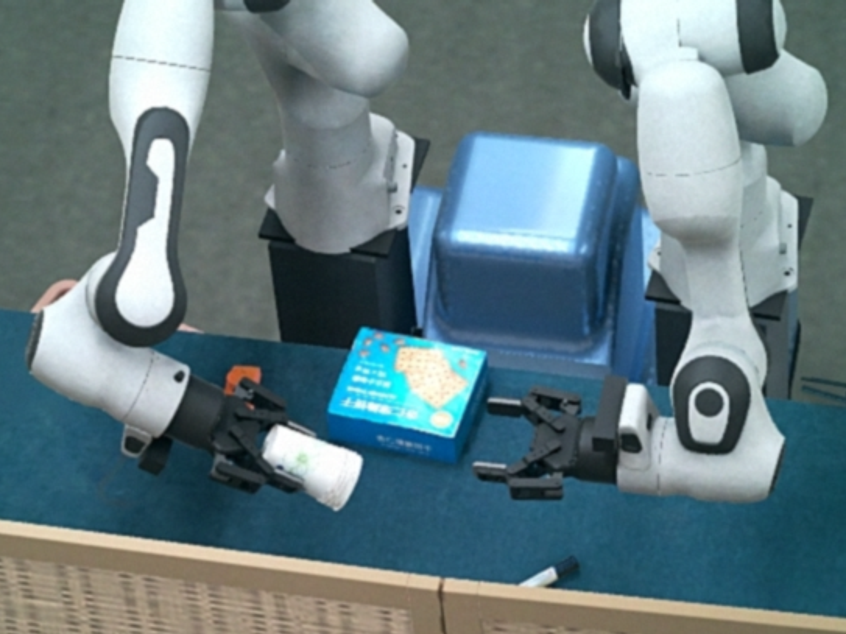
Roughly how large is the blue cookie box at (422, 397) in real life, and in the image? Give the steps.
True size ≈ 17.2 cm
Edges: (338, 380), (478, 409)
Size in pixels = sqrt((478 - 338)^2 + (409 - 380)^2) = 143 px
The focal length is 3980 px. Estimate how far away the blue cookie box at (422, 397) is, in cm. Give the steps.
Distance from the camera = focal length * true size / size in pixels = 3980 * 17.2 / 143 = 478.7 cm
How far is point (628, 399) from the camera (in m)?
4.39
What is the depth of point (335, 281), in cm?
504.3
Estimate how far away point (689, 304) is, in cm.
489.9
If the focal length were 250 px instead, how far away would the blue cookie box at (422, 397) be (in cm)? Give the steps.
Distance from the camera = focal length * true size / size in pixels = 250 * 17.2 / 143 = 30.1 cm
